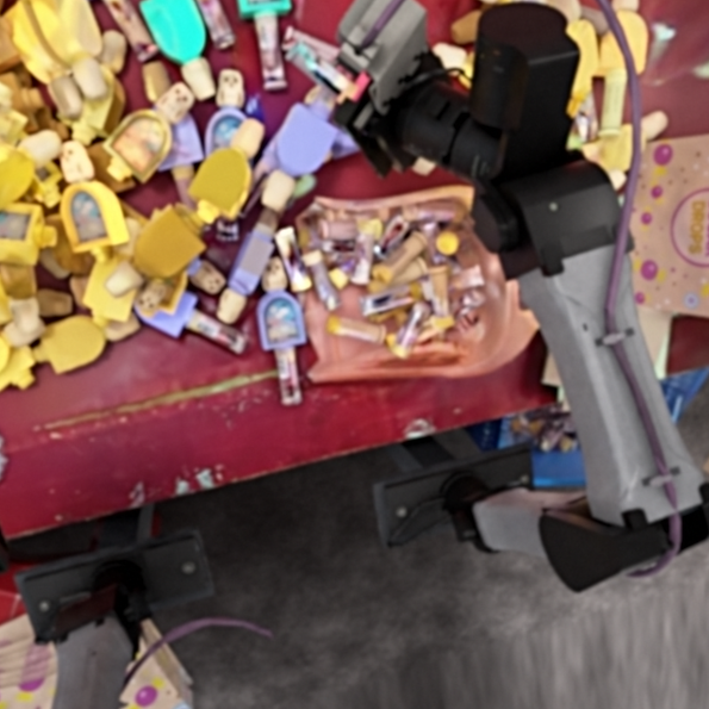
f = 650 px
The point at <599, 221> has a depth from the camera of 43.7 cm.
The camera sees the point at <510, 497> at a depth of 68.5 cm.
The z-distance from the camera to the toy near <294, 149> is 65.9 cm.
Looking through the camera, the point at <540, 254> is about 42.8 cm away.
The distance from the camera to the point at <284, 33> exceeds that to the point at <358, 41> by 27.8 cm.
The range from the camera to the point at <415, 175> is 77.6 cm.
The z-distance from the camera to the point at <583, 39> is 72.8 cm.
